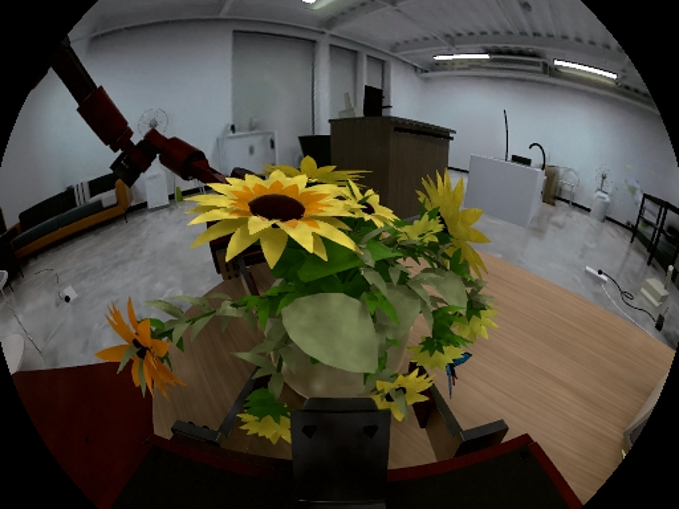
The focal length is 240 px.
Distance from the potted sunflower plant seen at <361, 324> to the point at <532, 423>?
Straight line: 187 mm.
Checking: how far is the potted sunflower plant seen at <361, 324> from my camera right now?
92 mm from the camera.
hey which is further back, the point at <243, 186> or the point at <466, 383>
The point at <466, 383>, it's more distant.
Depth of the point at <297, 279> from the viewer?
Maybe 116 mm.
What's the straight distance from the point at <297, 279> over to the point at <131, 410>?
roughly 383 mm
